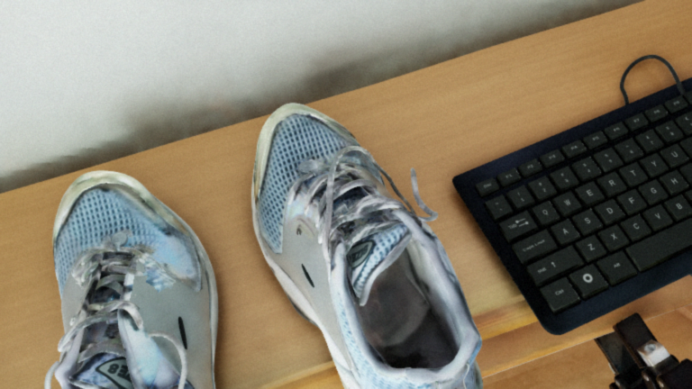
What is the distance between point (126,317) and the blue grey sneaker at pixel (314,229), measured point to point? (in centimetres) Going straight from point (126,317) to the blue grey sneaker at pixel (314,229) covers 13.0 centimetres.
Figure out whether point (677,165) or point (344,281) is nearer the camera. Of point (344,281) and point (677,165), the one in front from the camera's view is point (344,281).
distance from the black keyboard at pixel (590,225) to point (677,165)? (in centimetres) The distance of the black keyboard at pixel (590,225) from point (677,165) is about 8.9 centimetres.
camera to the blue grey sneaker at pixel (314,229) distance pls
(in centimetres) The distance from the camera to the blue grey sneaker at pixel (314,229) is 51.2 centimetres.
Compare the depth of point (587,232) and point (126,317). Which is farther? As for point (587,232) and point (126,317), the farther away is point (587,232).
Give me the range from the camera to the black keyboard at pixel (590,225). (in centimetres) The black keyboard at pixel (590,225) appears at a camera distance of 57.3 centimetres.
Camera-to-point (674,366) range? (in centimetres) Measured from the camera, point (674,366) is 56.0 centimetres away.
